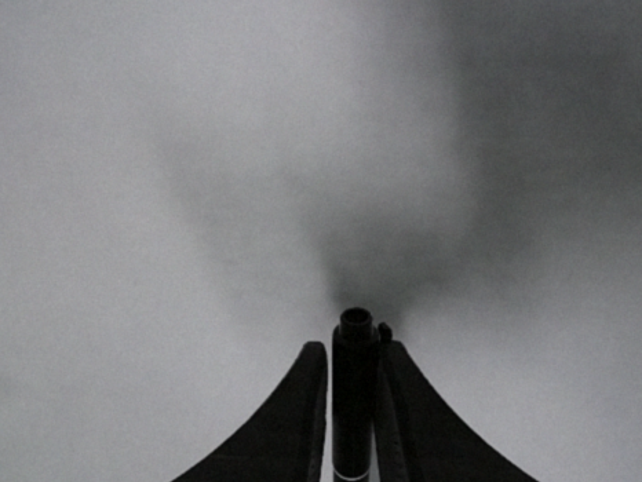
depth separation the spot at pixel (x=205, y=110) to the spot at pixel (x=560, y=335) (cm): 2.2
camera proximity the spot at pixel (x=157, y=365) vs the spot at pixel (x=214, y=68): spot at pixel (x=214, y=68)
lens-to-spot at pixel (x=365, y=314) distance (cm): 10.8
